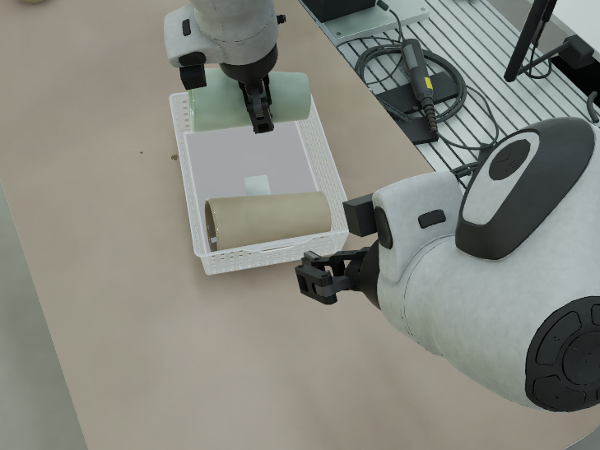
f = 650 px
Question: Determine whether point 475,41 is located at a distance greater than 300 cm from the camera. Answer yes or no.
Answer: No

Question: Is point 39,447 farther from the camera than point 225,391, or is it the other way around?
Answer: point 39,447

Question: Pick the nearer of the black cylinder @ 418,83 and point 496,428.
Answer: point 496,428

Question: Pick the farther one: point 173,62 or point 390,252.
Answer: point 173,62

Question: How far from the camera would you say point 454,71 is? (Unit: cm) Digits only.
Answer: 134.3

